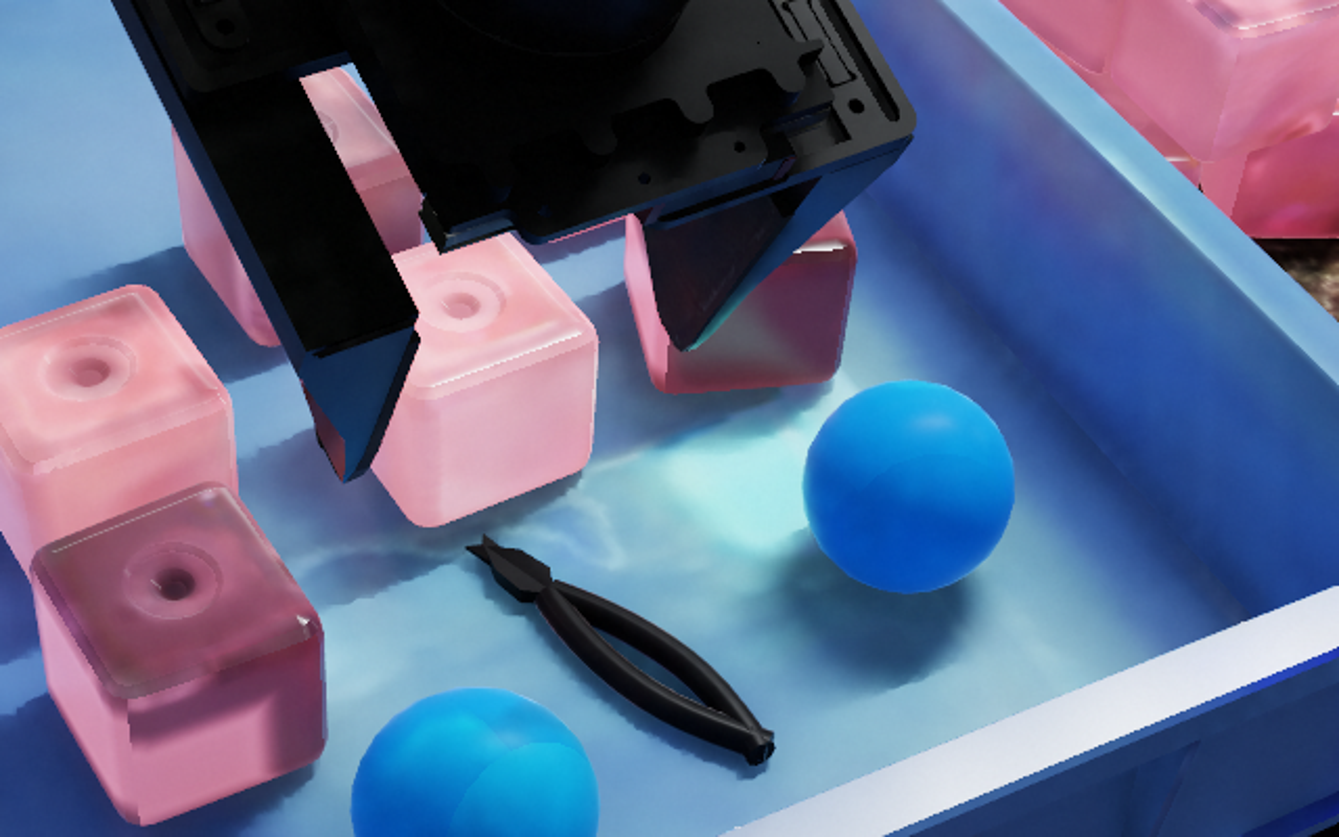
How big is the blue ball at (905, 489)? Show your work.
True span ≈ 5.6 cm
Endpoints: (860, 581), (955, 391)
Span in the image = √((955 - 860)² + (581 - 391)²) = 212 px
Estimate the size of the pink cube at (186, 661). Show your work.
True span ≈ 7.3 cm
Endpoints: (126, 510), (238, 790)
Span in the image = √((238 - 126)² + (790 - 510)²) = 302 px
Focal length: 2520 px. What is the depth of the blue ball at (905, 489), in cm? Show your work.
Distance from the camera = focal length × true span / span in the image = 2520 × 5.6 / 212 = 66.6 cm
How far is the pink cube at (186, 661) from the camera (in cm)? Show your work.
Distance from the camera = focal length × true span / span in the image = 2520 × 7.3 / 302 = 60.9 cm
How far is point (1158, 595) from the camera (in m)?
0.687
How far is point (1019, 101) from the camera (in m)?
0.713
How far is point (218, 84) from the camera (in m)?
0.439
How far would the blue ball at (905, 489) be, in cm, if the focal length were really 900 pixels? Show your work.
Distance from the camera = focal length × true span / span in the image = 900 × 5.6 / 212 = 23.8 cm
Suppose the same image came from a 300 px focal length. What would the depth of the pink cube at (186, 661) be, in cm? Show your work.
Distance from the camera = focal length × true span / span in the image = 300 × 7.3 / 302 = 7.3 cm
